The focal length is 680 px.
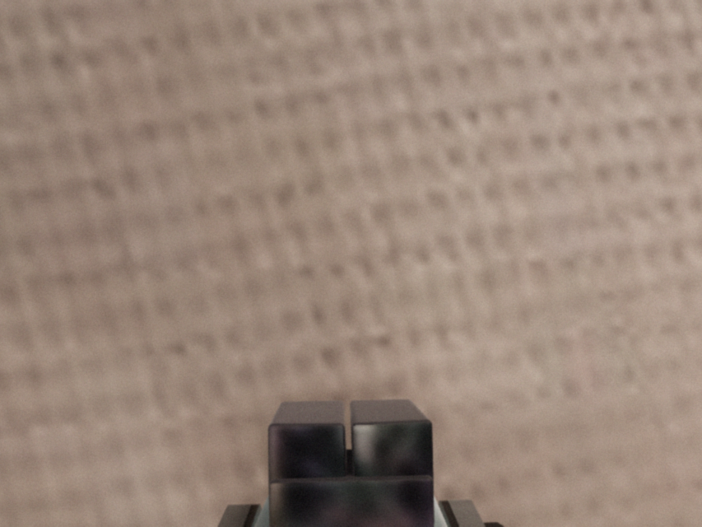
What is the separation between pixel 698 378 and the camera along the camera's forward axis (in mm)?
190

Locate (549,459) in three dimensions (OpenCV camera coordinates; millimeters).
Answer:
(56, 55, 190)

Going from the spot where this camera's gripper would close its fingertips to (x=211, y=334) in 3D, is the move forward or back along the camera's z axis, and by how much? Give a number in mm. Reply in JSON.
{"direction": "forward", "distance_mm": 45}

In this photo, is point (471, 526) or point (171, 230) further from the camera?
point (171, 230)

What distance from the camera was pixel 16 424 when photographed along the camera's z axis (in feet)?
0.611

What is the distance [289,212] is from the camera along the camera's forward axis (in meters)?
0.186

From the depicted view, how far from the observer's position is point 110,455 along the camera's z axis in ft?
0.614

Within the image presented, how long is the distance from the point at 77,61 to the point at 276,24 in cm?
5.4

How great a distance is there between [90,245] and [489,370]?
11.4 centimetres

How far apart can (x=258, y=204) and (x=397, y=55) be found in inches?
2.19

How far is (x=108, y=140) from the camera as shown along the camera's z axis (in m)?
0.185

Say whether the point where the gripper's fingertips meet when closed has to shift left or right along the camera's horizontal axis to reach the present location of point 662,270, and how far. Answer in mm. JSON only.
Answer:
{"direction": "right", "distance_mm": 87}

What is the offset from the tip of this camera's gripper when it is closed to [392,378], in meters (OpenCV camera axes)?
(0.011, -0.030, 0.046)

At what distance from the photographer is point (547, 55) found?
0.612ft

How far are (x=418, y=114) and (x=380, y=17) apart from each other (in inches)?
1.10

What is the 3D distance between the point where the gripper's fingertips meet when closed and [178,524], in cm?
6.7

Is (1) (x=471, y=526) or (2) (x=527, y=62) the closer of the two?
(1) (x=471, y=526)

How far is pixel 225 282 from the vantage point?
0.612ft

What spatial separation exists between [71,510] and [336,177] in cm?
11.6

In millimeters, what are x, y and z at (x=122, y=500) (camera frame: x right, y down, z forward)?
(-63, 65, 187)

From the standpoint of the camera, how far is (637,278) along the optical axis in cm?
18.9

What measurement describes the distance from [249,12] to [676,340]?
14.9cm

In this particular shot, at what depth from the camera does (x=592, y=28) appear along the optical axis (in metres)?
0.187

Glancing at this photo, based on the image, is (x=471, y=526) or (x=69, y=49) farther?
(x=69, y=49)

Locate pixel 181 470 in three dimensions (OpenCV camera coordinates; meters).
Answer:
(-0.047, 0.057, 0.188)
